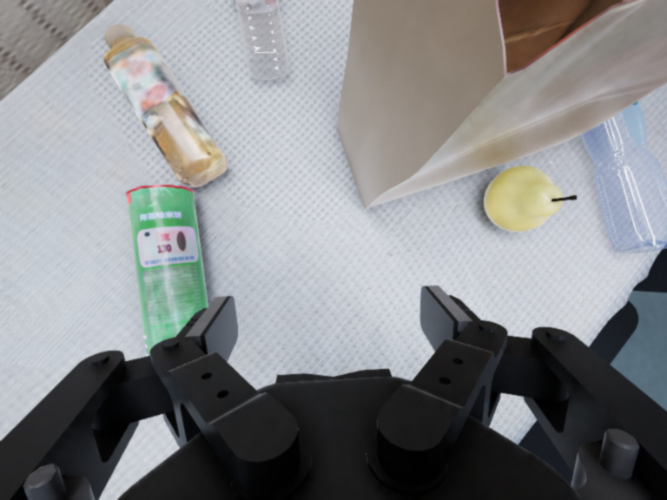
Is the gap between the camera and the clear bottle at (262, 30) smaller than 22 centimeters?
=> no
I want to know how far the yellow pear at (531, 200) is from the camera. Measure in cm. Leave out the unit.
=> 33.6
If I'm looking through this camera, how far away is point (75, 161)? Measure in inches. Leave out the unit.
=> 14.4
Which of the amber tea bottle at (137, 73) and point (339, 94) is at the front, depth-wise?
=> amber tea bottle at (137, 73)
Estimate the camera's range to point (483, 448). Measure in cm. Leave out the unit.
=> 6.3
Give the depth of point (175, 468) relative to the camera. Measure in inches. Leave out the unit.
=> 2.4
